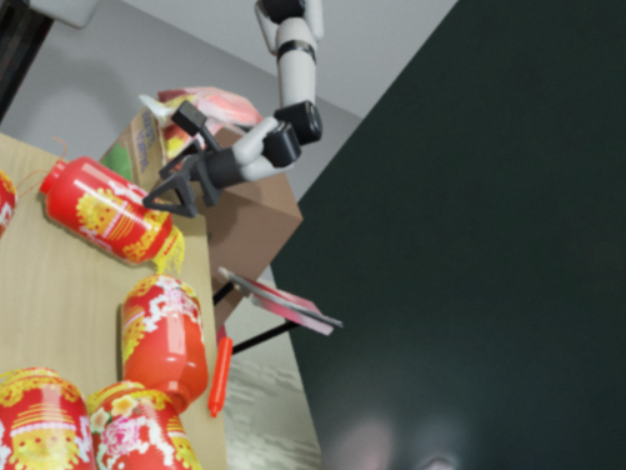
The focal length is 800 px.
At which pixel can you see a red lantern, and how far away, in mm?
(81,206), 1162 mm

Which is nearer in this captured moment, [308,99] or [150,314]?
[150,314]

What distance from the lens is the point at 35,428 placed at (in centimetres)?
81.2

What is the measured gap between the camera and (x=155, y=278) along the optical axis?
111.0cm

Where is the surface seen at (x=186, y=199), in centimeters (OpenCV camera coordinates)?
(-17.7, -5.0, 112.2)

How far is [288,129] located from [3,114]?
888 millimetres

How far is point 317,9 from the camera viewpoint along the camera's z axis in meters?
1.337

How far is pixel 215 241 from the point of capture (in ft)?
5.065

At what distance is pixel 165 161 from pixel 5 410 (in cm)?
65.1

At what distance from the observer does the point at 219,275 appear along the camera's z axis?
5.262 feet

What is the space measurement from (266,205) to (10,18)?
64.0cm

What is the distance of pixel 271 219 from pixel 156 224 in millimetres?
382

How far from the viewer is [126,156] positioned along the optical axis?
1.588 meters

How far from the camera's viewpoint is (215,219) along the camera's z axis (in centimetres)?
150.8

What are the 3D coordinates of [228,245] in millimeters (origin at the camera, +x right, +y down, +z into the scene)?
(-165, 20, 1558)

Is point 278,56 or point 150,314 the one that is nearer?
point 150,314

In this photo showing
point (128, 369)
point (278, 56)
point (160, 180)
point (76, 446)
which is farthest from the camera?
point (160, 180)

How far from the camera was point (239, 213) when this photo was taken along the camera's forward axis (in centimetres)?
151.2
